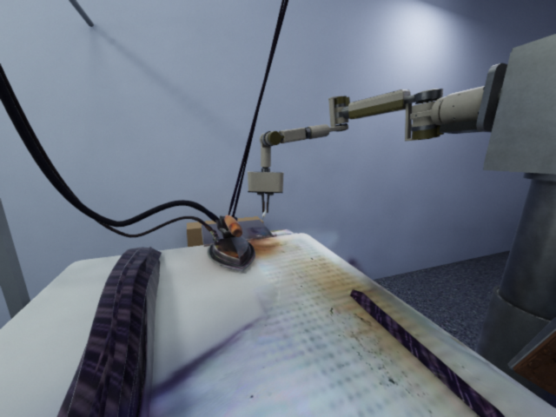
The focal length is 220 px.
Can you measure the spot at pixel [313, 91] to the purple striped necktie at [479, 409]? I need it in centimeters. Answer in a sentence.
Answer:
From the spot at pixel [313, 91] to the purple striped necktie at [479, 409] it is 177.2 centimeters.
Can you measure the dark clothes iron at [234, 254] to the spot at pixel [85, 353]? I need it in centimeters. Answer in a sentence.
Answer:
From the dark clothes iron at [234, 254] to the spot at pixel [85, 353] it is 43.5 centimeters.
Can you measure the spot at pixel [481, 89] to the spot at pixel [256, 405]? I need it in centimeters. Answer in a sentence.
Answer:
From the spot at pixel [481, 89] to the spot at pixel [256, 405] it is 87.3 centimeters.
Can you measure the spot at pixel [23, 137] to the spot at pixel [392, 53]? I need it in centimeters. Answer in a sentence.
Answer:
From the spot at pixel [23, 137] to the spot at pixel [392, 53] it is 229.5 centimeters.
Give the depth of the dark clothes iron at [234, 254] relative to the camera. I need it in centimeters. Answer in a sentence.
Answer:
The distance between the camera and the dark clothes iron at [234, 254] comes out to 71.3 centimeters.
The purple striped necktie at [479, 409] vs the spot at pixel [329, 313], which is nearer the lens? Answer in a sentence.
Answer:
Depth-wise, of the purple striped necktie at [479, 409] and the spot at pixel [329, 313], the nearer is the purple striped necktie at [479, 409].
